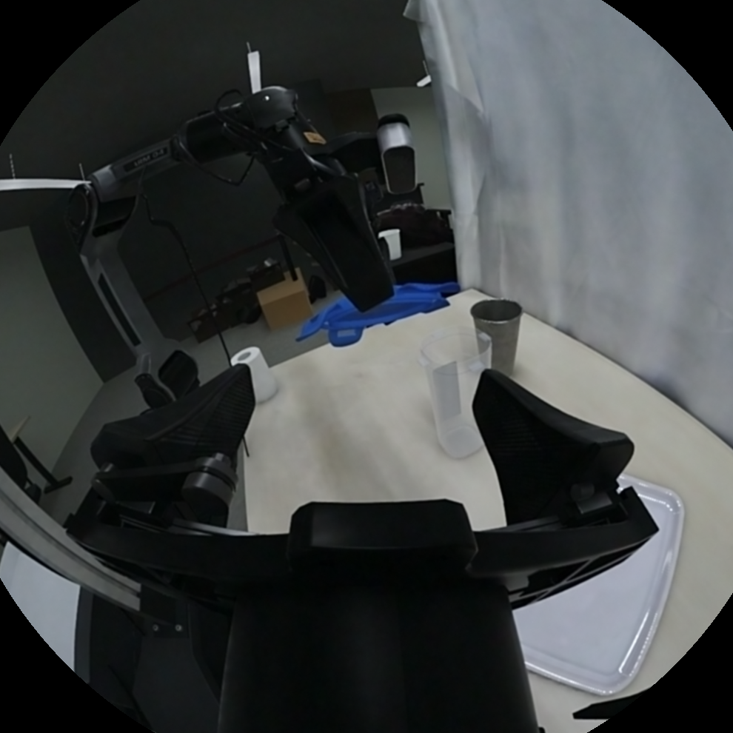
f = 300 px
Q: Pixel (565, 498) from the blue lid at (403, 300), distance (inches)? Reply in plain English.
A: The distance is about 5.4 inches.
Q: What's the depth to the blue lid at (403, 300) (inches)? Reply in plain English.
A: Estimated at 6.8 inches.
Q: Estimate the distance that separates pixel (685, 446) and pixel (553, 611). In inches, please. Reply in plain English.
A: It's about 12.5 inches.
Q: camera distance: pixel (685, 446) less than pixel (349, 155)?
A: No
Q: please estimate depth for pixel (362, 354)
In inches, please. Reply in plain English.
A: 26.2 inches from the camera.
